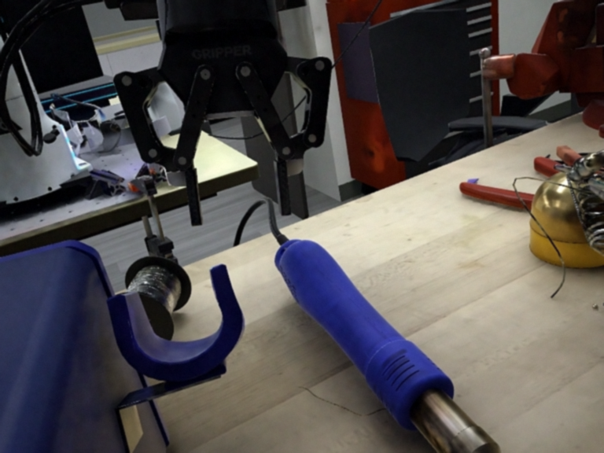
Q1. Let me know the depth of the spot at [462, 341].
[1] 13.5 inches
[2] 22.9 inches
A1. 1

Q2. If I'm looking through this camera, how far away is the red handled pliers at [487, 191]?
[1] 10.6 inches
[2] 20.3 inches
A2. 2

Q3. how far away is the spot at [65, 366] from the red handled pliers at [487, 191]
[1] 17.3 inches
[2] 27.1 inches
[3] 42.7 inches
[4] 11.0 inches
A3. 1

